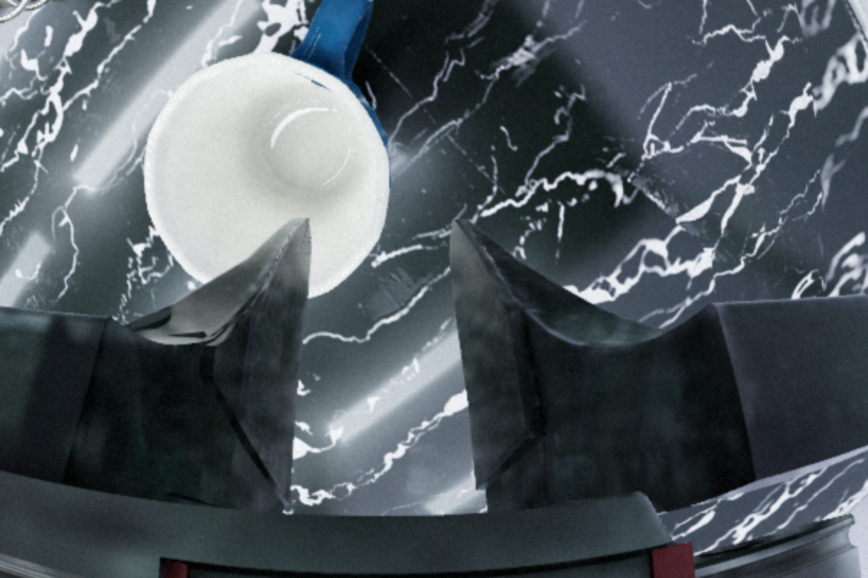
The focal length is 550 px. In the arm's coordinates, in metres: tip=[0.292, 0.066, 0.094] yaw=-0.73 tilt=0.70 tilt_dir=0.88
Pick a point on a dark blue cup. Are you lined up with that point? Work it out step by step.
Dark blue cup: pixel (205, 167)
Spot straight below the gripper: (384, 191)
Error right in the image ≈ -0.077 m
Error up in the image ≈ 0.001 m
Image right, in the arm's axes = (cos(yaw), sin(yaw)) = (cos(-0.73), sin(-0.73)) = (0.745, -0.667)
Image up, in the arm's axes = (-sin(yaw), cos(yaw)) = (0.667, 0.745)
Move = error right × image right + error up × image up = -0.077 × (0.745, -0.667) + 0.001 × (0.667, 0.745) = (-0.057, 0.052) m
Goal = tip + move = (0.292, 0.066) + (-0.057, 0.052) = (0.235, 0.118) m
Distance to move = √((-0.057)² + 0.052²) = 0.077 m
Lined up (within 0.02 m)? 0.077 ≥ 0.02, so no
